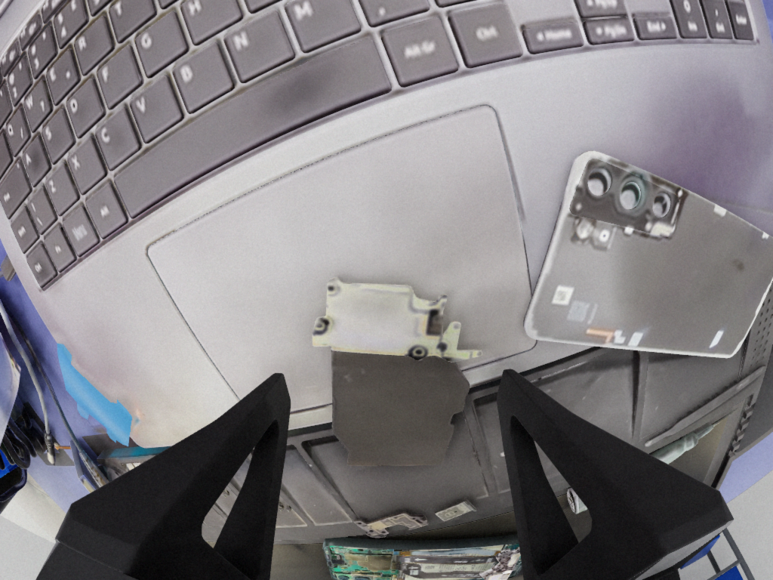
If the jaws kept going straight ahead, would they pass within 2 cm of the dark grey sheet at (383, 374)?
a: No b: Yes
Answer: b
How far is the phone back cover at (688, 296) laterally from where the fingertips are?
a: right 12.0 cm b: left 12.0 cm
Answer: a
Tell me how much farther the gripper must advance to line up with the dark grey sheet at (383, 374).
Answer: 1.4 cm.
Sideways distance, fingertips to the spot at pixel (79, 431)?
a: right 23.0 cm b: left 23.0 cm
Answer: b
Horizontal and vertical move so the jaws point at the spot at pixel (211, 226)?
a: right 5.7 cm, up 4.7 cm b: right 5.7 cm, down 4.7 cm c: left 5.7 cm, down 4.7 cm d: left 5.7 cm, up 4.7 cm
Answer: d
How far back from the lens is the phone back cover?
a: 7.0 cm b: 10.9 cm
Answer: b
What vertical correction in the tool frame aligns the tool tip with the phone back cover?
a: up 2.5 cm b: down 2.5 cm
Answer: a
